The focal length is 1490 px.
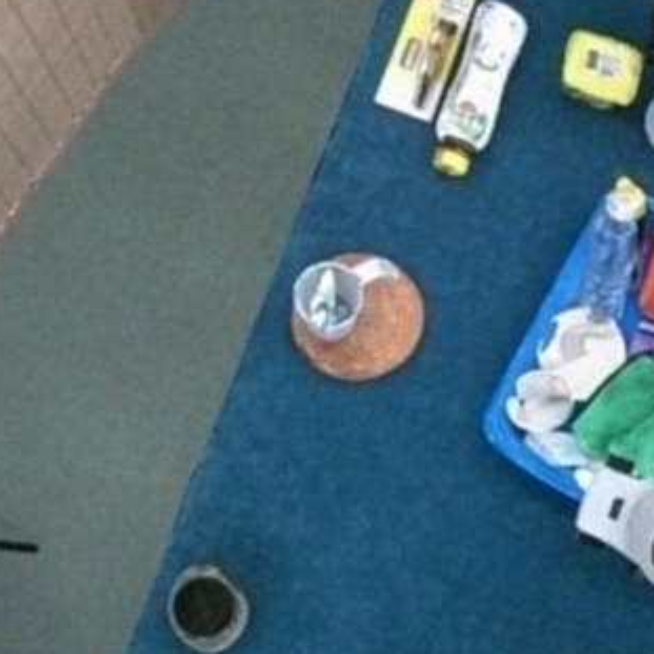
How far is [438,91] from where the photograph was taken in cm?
189.1

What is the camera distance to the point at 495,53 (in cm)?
183.6

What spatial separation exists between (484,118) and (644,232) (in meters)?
0.241

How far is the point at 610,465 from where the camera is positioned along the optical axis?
1428 mm

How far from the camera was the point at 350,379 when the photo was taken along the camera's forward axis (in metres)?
1.814

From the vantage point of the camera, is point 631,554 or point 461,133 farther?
point 461,133

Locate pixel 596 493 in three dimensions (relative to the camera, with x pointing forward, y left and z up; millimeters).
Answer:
(1406, -253, -156)

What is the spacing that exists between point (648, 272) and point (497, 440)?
0.281 metres

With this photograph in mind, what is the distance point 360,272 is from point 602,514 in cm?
45.8

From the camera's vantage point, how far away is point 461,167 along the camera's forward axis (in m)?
1.821

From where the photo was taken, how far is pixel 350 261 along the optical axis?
72.50 inches

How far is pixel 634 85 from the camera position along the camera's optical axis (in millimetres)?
1829

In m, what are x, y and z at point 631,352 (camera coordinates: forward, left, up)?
(1.792, -0.368, -0.031)

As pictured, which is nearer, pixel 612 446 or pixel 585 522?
pixel 585 522

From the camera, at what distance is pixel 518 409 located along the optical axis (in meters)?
1.785

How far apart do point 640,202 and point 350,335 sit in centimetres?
38.3
